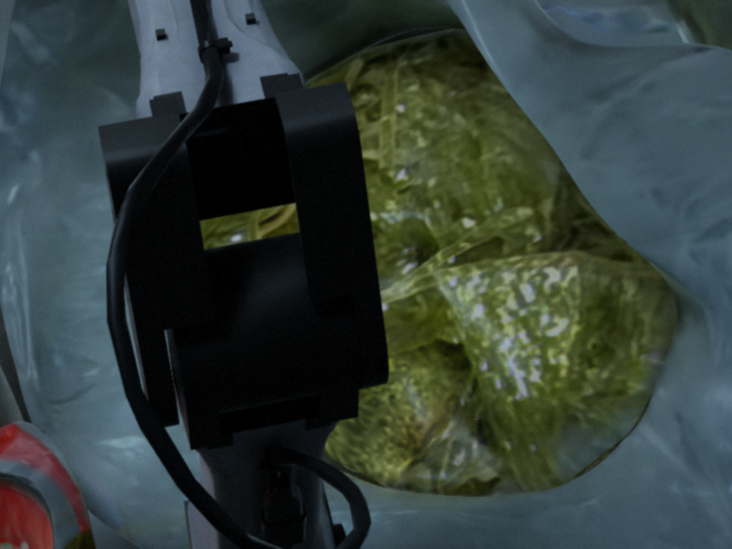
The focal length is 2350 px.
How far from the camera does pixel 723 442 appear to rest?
1.66 m

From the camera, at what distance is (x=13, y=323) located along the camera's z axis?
155.9cm

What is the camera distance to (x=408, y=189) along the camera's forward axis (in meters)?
1.74

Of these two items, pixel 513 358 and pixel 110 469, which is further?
pixel 513 358

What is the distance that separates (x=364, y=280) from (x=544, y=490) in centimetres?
83.2

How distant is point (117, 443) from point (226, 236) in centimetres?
24.4

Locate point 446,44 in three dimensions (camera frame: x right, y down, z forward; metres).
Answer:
(0.062, -0.176, 1.804)

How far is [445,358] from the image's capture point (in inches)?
67.26

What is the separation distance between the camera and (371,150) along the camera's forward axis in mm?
1762

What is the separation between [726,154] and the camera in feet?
5.37

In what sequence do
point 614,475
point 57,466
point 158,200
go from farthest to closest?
1. point 614,475
2. point 57,466
3. point 158,200

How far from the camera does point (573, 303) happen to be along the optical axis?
1.71 meters

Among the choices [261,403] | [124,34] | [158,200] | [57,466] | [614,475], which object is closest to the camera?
[158,200]

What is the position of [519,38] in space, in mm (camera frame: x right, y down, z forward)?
(105, -162, 1609)

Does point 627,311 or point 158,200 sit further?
point 627,311

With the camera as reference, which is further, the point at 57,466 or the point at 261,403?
the point at 57,466

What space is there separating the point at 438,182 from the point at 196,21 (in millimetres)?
886

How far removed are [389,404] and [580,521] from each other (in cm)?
16.8

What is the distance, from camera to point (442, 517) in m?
1.60

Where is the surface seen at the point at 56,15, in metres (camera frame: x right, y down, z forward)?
(-0.226, -0.189, 1.719)

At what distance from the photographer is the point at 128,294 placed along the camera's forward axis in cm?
86.3

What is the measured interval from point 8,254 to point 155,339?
0.75 metres

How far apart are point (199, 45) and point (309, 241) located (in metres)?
0.08
